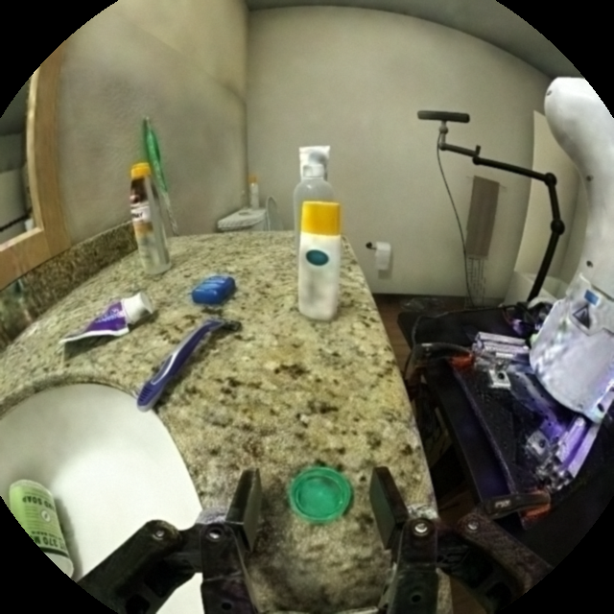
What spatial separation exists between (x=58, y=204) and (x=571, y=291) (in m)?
0.81

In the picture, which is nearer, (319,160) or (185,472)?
(185,472)

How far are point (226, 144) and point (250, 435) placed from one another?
1.41 metres

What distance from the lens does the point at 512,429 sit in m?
0.21

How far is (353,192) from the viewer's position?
5.163 ft

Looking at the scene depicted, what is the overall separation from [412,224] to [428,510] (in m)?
1.88

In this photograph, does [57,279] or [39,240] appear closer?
[39,240]

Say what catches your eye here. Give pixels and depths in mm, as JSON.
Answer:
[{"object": "toilet lid", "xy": [274, 215], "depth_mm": 1251}, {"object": "blue dental floss box", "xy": [214, 294], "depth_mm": 273}, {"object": "purple razor", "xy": [153, 394], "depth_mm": 148}, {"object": "spray bottle", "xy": [152, 259], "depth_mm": 360}, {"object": "small bottle", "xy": [314, 304], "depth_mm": 245}]

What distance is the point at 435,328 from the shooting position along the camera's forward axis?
43.3 cm

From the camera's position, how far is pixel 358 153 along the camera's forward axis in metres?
1.43

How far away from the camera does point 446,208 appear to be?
5.130 feet

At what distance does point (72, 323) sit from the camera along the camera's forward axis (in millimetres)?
240

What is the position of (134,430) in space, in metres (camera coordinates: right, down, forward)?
(-0.189, 0.135, 0.202)

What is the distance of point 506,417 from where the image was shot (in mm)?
230

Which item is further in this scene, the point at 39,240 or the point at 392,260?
the point at 392,260

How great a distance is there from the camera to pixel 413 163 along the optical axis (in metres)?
1.43

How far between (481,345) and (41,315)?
0.74m

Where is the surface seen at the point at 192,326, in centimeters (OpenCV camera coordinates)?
(-12.1, 2.1, 24.3)
